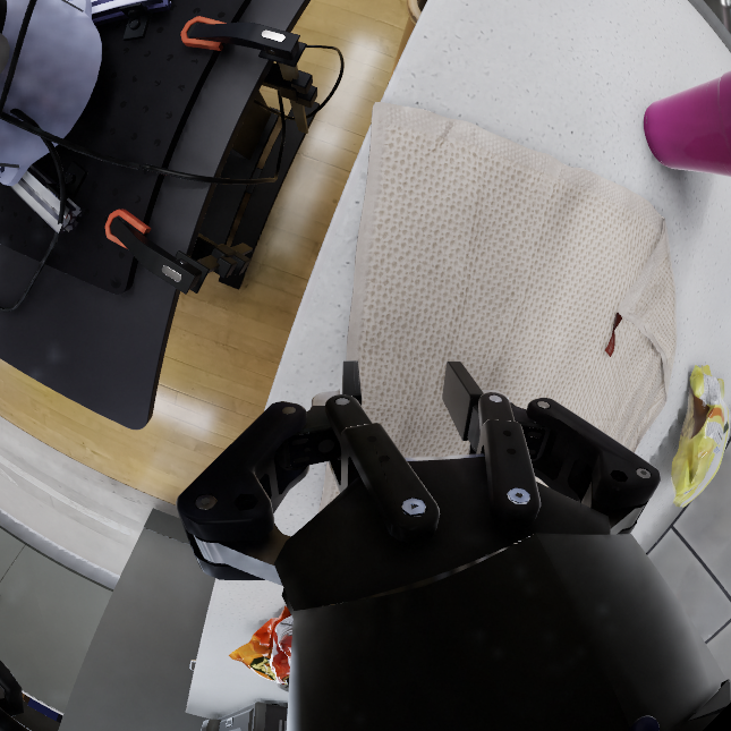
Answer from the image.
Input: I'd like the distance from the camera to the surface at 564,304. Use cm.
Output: It's about 22.9 cm away.
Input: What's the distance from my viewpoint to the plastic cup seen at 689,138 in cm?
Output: It's about 14.0 cm away.
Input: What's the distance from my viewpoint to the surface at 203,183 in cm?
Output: Approximately 24.9 cm.
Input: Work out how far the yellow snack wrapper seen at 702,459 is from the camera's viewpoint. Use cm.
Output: I'd say 23.6 cm.
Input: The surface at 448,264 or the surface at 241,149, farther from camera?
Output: Probably the surface at 241,149.
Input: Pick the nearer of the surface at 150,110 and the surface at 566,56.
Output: The surface at 566,56 is closer.
